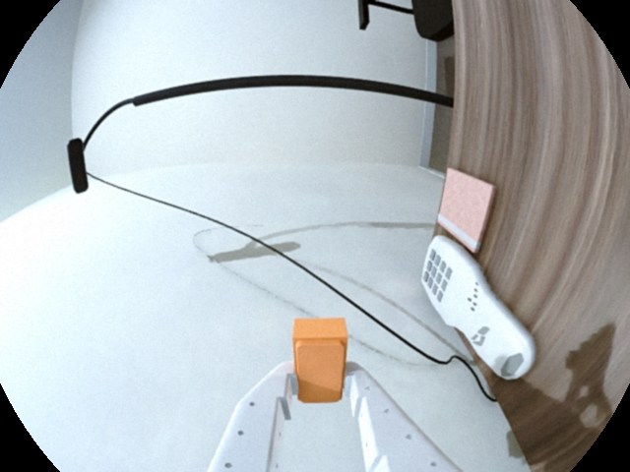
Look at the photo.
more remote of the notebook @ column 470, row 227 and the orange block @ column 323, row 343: notebook
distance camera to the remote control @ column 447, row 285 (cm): 24.4
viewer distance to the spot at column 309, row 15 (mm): 1051
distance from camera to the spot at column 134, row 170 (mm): 1390
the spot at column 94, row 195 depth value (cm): 84.9
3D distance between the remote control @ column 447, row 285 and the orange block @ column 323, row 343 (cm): 23.8
